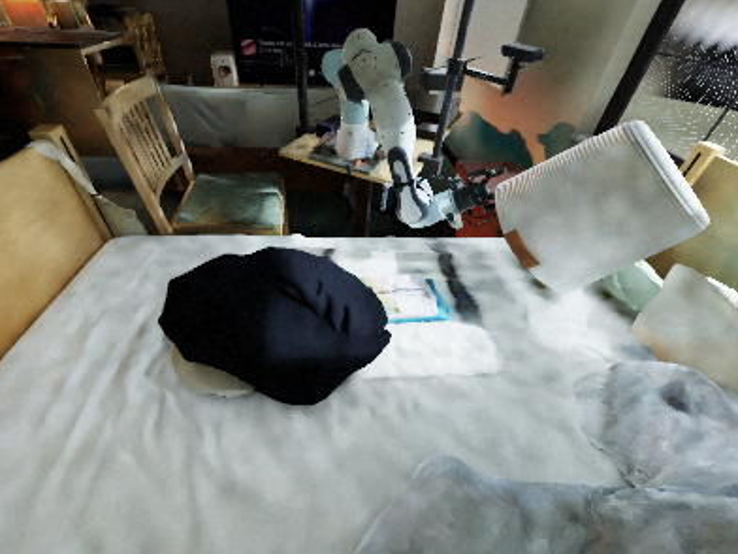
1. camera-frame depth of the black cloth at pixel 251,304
~31.5 in
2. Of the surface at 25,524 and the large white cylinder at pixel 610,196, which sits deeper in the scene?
The large white cylinder at pixel 610,196
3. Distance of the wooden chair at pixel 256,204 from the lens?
~53.2 in
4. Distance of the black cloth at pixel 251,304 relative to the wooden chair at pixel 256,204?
~27.4 in
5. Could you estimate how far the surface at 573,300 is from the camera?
~42.3 in
